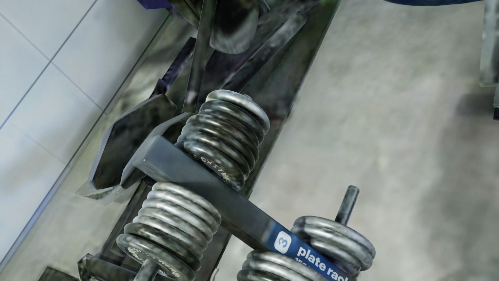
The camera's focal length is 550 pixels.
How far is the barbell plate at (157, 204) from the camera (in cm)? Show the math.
Physical size ≈ 11.6 cm
Edges: (146, 199), (212, 235)
Apparent size = √((212 - 146)² + (235 - 199)²) = 75 px
Depth = focal length × physical size / apparent size = 550 × 11.6 / 75 = 85.1 cm
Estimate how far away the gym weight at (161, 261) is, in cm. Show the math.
Physical size ≈ 13.0 cm
Edges: (117, 237), (194, 279)
Apparent size = √((194 - 117)² + (279 - 237)²) = 88 px
Depth = focal length × physical size / apparent size = 550 × 13.0 / 88 = 81.2 cm
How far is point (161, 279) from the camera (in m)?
2.007
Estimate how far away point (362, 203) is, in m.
1.977
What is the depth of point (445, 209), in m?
1.811
